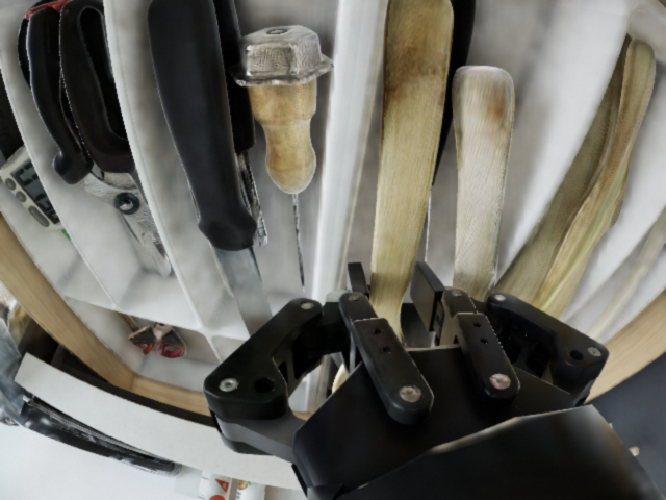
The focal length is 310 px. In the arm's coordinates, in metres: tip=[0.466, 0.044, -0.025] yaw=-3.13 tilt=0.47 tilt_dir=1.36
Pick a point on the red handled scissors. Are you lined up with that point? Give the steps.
Red handled scissors: pixel (164, 334)
Where the gripper would land: (384, 223)
Gap right in the picture ≈ -0.246 m
Gap up in the picture ≈ -0.196 m
Picture right, in the arm's axes = (cos(yaw), sin(yaw)) = (cos(-3.13), sin(-3.13)) = (-1.000, -0.012)
Picture up, in the arm's axes = (-sin(yaw), cos(yaw)) = (0.012, -1.000)
Move = gap right × picture right + gap up × picture up = -0.246 × (-1.000, -0.012) + (-0.196) × (0.012, -1.000) = (0.244, 0.199) m
New position = tip + move = (0.466, 0.044) + (0.244, 0.199) = (0.710, 0.243) m
Distance to move = √(0.244² + 0.199²) = 0.315 m
Lined up (within 0.02 m)? 0.315 ≥ 0.02, so no
